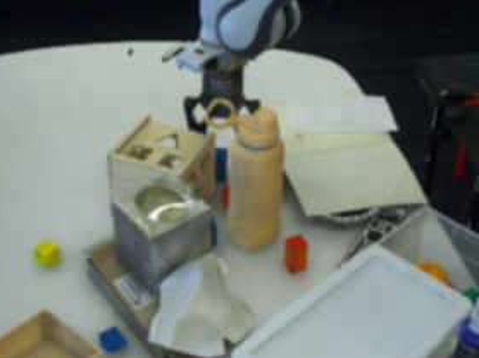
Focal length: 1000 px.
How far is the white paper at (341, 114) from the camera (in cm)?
206.7
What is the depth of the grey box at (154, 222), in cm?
157.8
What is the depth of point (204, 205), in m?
1.55
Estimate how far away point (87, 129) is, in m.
1.99
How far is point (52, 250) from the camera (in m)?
1.66
